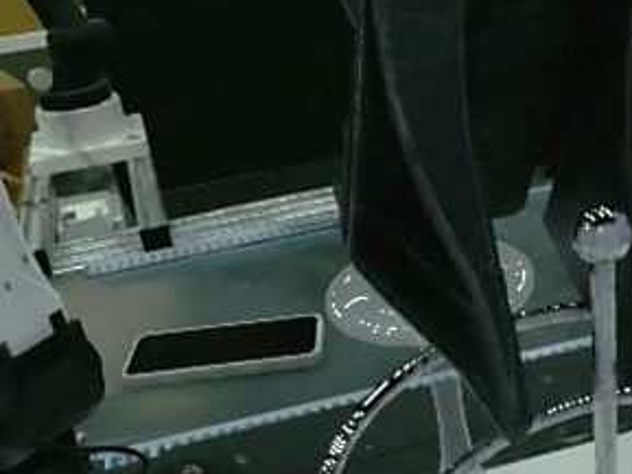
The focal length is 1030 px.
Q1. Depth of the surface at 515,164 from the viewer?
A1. 0.311 metres

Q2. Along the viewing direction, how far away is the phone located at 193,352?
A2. 0.875 metres

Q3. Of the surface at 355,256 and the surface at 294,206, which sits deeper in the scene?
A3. the surface at 294,206

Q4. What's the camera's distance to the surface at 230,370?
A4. 0.845 metres

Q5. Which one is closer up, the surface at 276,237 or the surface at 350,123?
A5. the surface at 350,123

